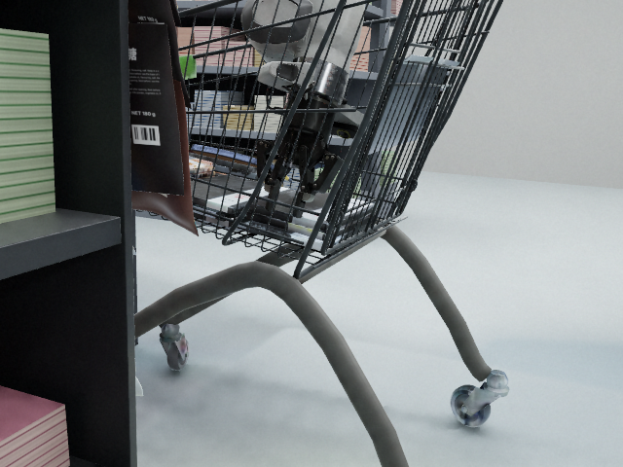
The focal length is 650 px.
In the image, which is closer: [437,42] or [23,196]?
[23,196]

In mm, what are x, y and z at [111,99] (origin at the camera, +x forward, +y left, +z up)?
(698, 215, 144)

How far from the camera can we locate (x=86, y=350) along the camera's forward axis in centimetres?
78.3

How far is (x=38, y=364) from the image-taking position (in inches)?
32.28

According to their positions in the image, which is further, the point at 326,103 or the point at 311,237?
the point at 326,103

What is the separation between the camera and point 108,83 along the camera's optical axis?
0.70m

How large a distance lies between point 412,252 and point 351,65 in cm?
151.8

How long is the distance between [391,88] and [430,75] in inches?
6.21

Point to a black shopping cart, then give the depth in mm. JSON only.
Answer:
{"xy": [428, 79], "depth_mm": 989}

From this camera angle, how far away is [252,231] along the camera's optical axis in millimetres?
997

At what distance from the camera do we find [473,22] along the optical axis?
106.9 centimetres

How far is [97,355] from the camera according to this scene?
0.78 metres

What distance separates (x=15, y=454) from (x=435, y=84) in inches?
30.84

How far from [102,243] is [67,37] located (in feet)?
0.75

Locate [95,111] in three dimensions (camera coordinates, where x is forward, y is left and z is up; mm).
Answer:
(709, 236, 133)

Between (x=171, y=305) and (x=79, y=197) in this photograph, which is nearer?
(x=79, y=197)

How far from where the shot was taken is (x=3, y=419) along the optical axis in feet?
2.43

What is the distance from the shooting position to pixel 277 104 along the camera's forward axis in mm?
2749
